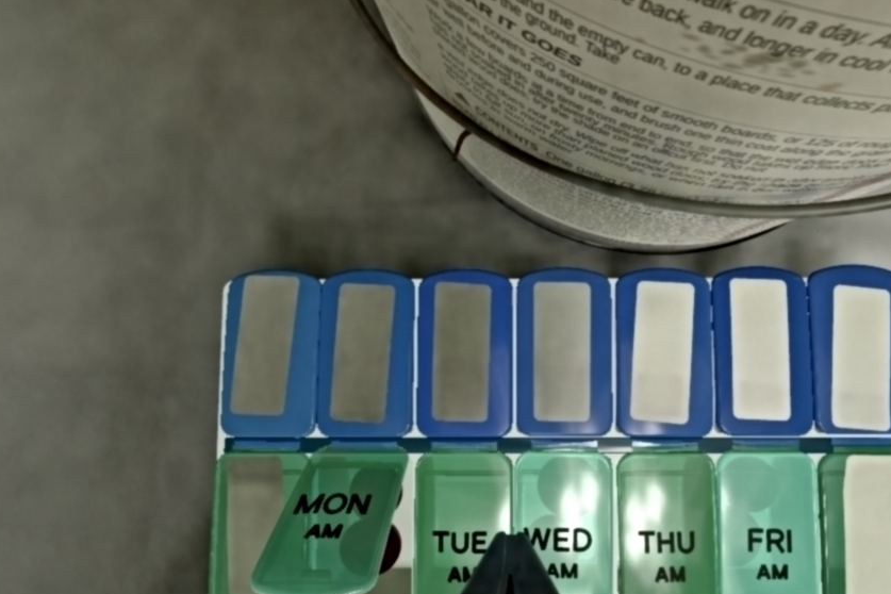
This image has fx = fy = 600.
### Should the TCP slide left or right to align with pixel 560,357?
right

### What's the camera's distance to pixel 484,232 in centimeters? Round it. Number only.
19

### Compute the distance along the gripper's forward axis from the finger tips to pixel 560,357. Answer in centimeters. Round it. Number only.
5

